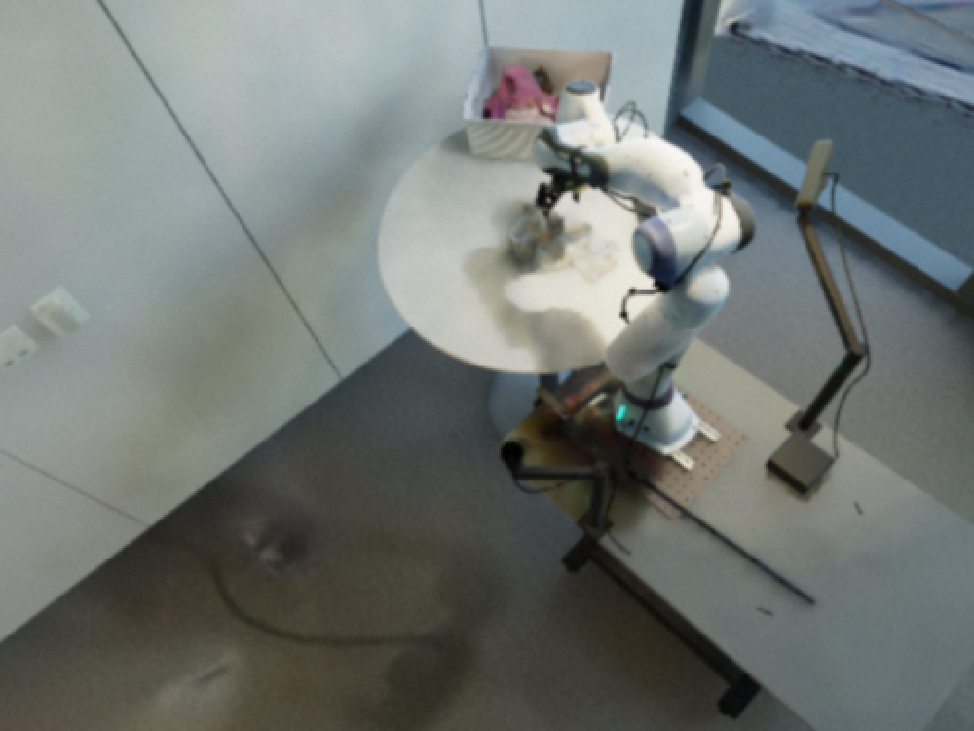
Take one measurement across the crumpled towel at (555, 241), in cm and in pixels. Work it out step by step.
True size ≈ 30.1 cm
Edges: (508, 230), (617, 257)
Size in the image = √((617 − 508)² + (257 − 230)²) = 112 px
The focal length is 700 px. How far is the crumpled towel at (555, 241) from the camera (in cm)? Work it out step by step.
Distance from the camera = focal length × true size ÷ size in the image = 700 × 30.1 ÷ 112 = 188.1 cm
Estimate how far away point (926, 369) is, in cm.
273.5
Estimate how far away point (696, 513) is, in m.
1.720
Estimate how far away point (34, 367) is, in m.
1.992
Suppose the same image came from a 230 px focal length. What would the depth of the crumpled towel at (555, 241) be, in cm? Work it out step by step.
Distance from the camera = focal length × true size ÷ size in the image = 230 × 30.1 ÷ 112 = 61.8 cm
